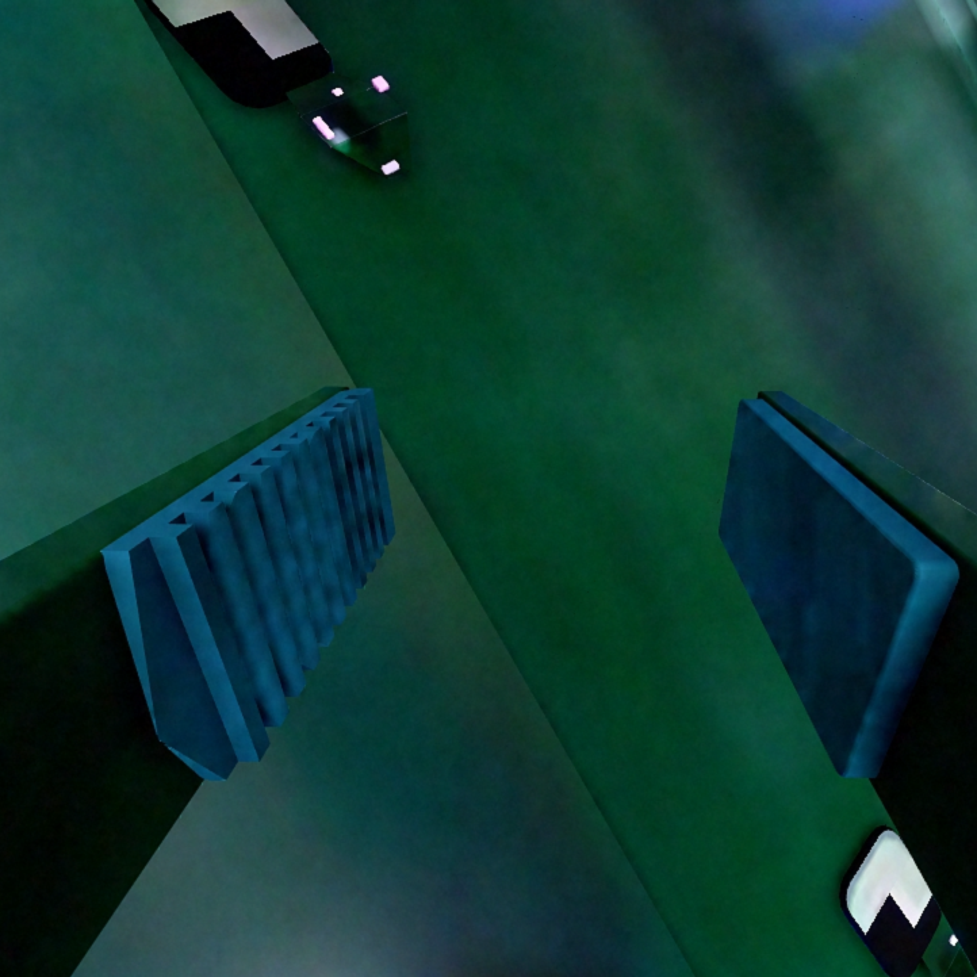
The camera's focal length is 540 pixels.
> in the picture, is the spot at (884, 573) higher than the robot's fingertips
no
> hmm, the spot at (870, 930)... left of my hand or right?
right
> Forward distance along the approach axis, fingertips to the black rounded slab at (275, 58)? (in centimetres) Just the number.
12.6
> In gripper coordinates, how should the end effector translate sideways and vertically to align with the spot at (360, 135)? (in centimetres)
6.1 left; 5.9 up
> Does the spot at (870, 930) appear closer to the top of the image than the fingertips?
no
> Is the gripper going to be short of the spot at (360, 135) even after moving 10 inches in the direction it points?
no
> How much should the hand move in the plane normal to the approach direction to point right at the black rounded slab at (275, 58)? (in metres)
0.085 left; 0.079 up
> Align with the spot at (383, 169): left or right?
left
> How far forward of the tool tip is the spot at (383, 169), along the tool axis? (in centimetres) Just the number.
11.9
